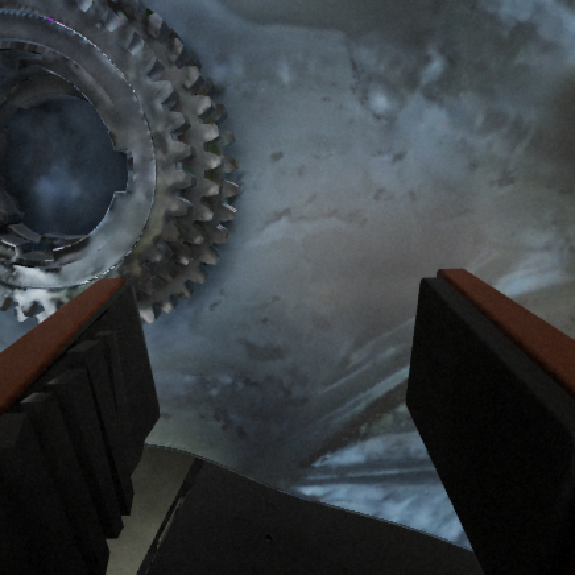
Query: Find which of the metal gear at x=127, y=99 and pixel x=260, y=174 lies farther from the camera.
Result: Pixel x=260, y=174
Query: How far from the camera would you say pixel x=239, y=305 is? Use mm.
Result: About 142 millimetres
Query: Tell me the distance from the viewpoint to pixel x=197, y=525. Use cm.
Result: About 55.5 centimetres
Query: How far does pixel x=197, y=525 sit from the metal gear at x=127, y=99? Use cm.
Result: About 61.0 centimetres
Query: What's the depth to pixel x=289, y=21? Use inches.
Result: About 4.7 inches
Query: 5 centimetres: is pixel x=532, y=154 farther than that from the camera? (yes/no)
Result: Yes
